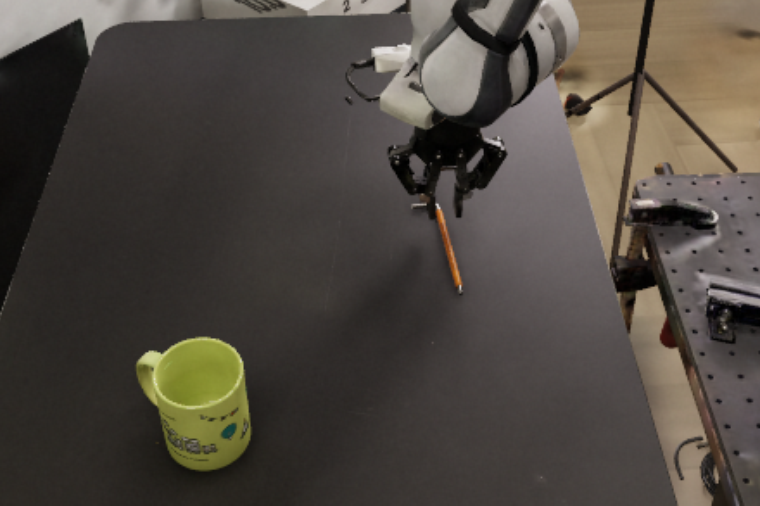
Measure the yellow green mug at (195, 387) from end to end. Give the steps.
Physical span ≈ 12.6 cm
Edges: (180, 342), (222, 467)
Span in pixels = sqrt((222 - 180)^2 + (467 - 342)^2) = 132 px
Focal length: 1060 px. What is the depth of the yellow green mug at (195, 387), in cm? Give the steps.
Distance from the camera = focal length * physical span / span in pixels = 1060 * 12.6 / 132 = 101.2 cm
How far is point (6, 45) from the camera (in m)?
1.881
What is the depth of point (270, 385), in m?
1.099
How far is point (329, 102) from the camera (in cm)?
150.2
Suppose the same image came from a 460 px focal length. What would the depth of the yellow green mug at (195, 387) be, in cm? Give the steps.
Distance from the camera = focal length * physical span / span in pixels = 460 * 12.6 / 132 = 43.9 cm
